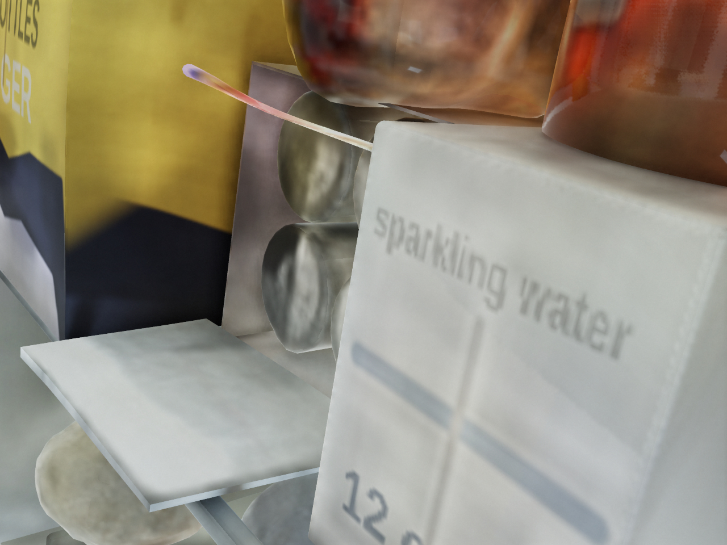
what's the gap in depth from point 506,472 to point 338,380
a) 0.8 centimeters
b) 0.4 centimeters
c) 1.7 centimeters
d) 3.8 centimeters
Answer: d)
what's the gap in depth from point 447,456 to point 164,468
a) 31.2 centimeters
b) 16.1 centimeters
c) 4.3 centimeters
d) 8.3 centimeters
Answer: c)
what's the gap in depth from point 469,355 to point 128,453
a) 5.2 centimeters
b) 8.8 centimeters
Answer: a)
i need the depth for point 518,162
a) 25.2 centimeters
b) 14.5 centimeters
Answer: b)
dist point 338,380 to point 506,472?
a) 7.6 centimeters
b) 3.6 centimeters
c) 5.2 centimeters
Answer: c)
